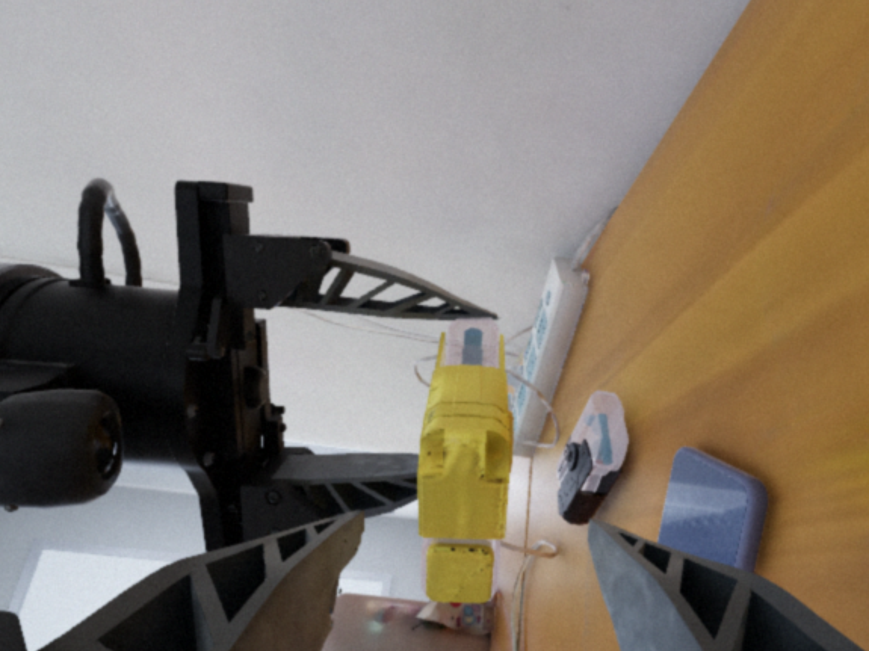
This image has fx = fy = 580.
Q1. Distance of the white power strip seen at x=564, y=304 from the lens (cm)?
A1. 53.9

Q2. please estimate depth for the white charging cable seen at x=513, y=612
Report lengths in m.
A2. 0.579

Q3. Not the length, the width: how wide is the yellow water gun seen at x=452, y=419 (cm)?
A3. 2.3

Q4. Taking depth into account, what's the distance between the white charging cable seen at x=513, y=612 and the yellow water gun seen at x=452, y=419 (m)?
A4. 0.492

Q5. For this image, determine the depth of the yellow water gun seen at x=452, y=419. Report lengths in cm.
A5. 14.5

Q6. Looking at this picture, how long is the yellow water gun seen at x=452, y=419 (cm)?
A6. 9.2

